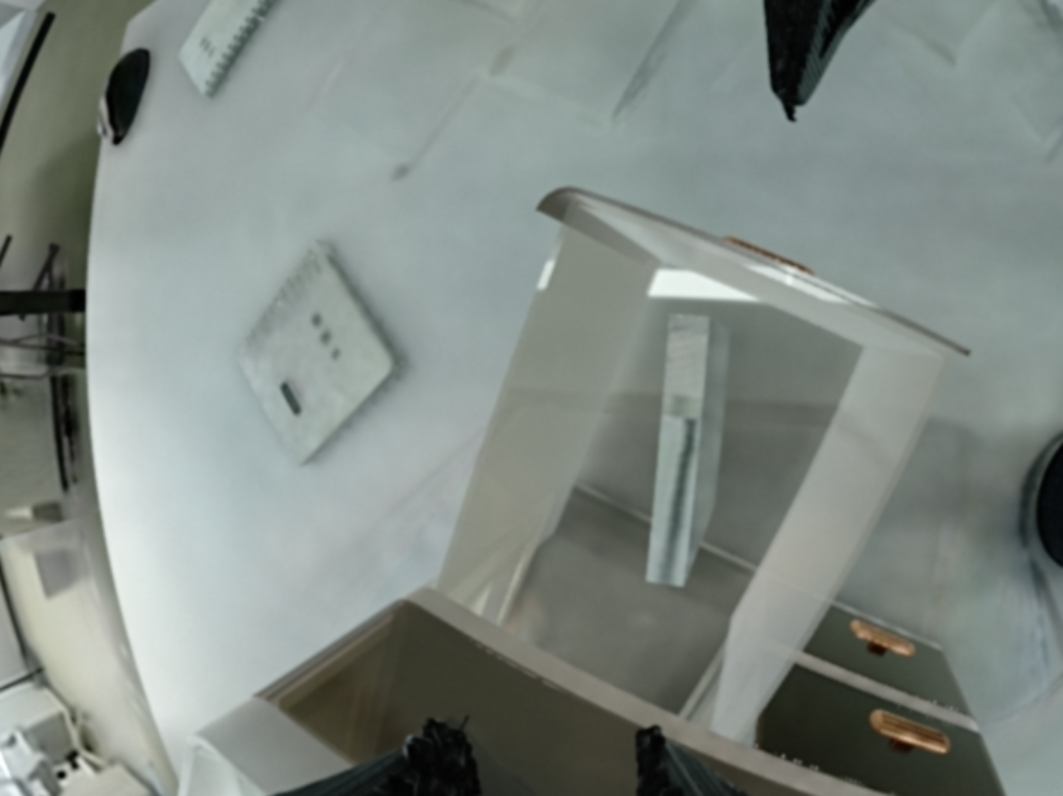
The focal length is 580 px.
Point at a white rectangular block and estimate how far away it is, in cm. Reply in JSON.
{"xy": [682, 534], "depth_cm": 16.3}
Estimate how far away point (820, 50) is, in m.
0.126
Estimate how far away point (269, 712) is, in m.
0.093
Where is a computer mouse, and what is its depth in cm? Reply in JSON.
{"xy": [132, 75], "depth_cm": 35.0}
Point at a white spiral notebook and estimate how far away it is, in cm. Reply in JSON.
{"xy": [203, 42], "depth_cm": 32.7}
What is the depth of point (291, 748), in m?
0.088
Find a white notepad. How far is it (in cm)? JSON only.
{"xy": [311, 321], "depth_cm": 31.4}
